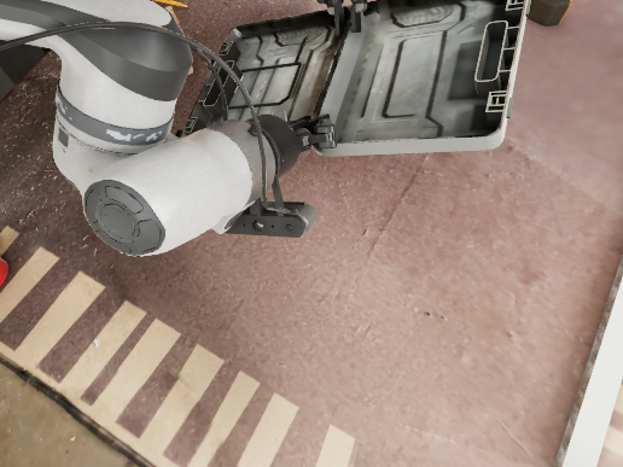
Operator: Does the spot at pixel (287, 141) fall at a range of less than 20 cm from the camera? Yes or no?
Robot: no
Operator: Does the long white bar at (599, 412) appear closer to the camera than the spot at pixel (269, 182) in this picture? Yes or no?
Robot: no
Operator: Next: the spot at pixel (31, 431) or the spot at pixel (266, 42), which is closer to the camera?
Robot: spot at pixel (31, 431)
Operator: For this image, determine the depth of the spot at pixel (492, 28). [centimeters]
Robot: 63.9
